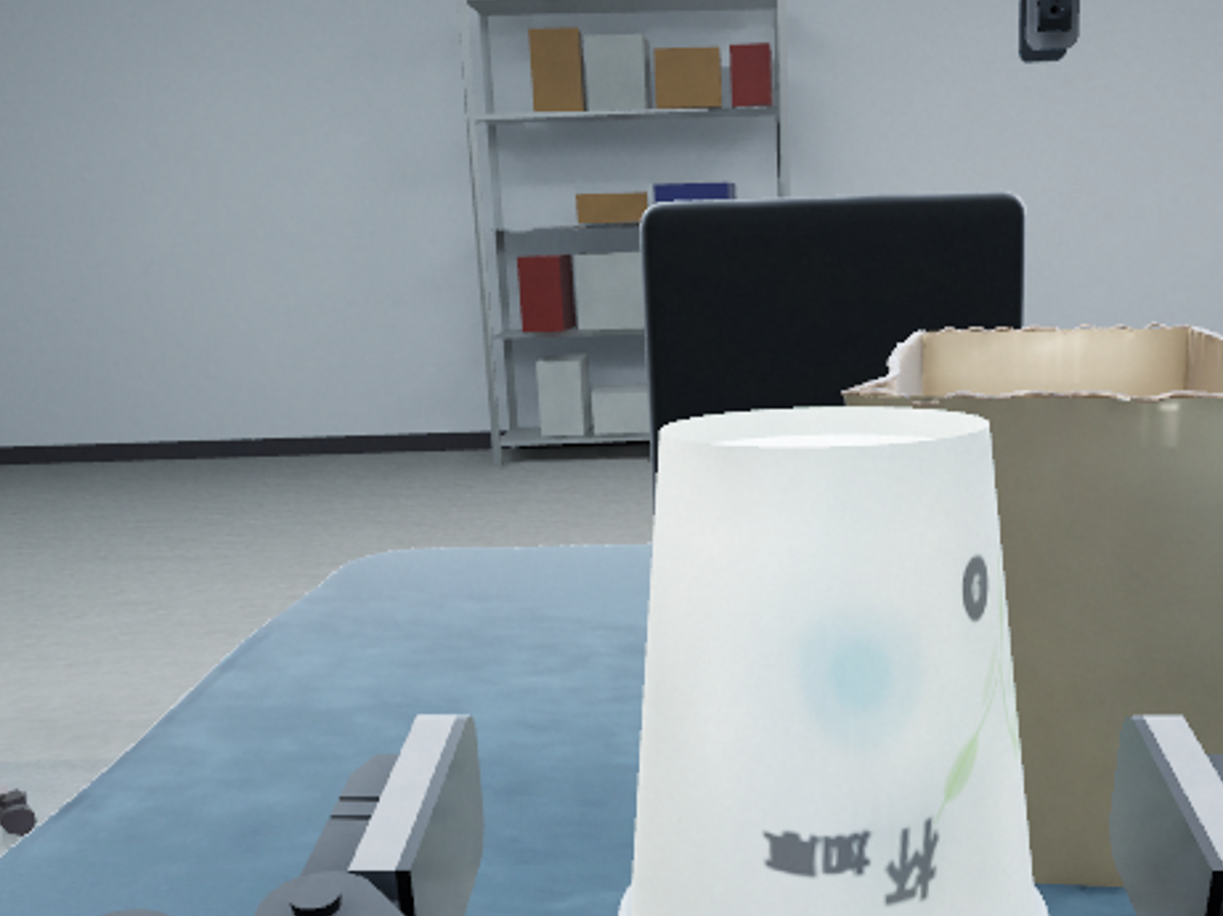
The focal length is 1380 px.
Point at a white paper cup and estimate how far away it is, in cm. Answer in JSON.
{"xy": [874, 558], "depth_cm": 19.8}
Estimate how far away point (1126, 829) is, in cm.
18.0
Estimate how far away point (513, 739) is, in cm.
59.0
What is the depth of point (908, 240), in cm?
154.3
